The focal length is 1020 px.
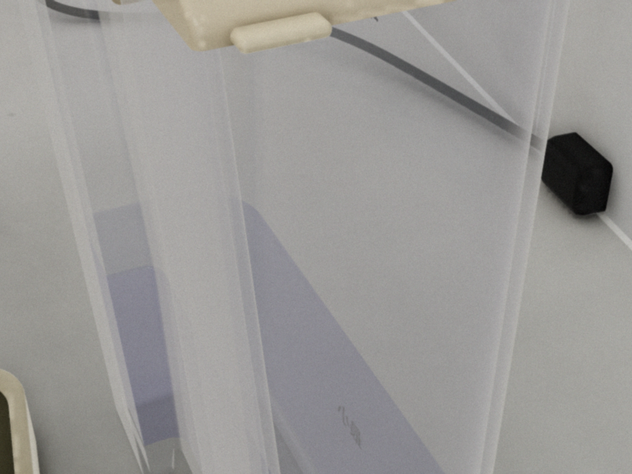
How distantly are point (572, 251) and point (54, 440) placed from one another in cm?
25.1

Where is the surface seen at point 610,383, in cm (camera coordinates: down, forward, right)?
(5.9, 40.9, 11.9)

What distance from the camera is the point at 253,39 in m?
0.12

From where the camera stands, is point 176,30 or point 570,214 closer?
point 176,30

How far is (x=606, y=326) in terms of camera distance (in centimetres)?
43.7

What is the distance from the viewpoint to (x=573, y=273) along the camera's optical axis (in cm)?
46.7

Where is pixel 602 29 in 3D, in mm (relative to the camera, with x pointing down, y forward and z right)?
(-97, 475, 134)

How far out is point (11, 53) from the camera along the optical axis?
65.0 centimetres

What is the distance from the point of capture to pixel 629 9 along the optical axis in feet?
1.48

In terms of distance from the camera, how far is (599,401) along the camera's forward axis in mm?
401

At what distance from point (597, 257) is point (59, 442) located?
256 millimetres

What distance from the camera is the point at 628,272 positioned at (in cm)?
46.8

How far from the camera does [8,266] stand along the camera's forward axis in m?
0.47

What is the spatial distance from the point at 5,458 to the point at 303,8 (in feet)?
0.86

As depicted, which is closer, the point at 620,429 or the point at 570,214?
the point at 620,429

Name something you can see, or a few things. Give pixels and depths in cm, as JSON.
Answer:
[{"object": "black power cord", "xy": [590, 175], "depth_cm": 48.6}]

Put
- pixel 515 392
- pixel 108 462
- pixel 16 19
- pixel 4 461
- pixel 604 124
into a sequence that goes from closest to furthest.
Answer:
pixel 4 461 < pixel 108 462 < pixel 515 392 < pixel 604 124 < pixel 16 19

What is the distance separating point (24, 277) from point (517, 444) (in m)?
0.23
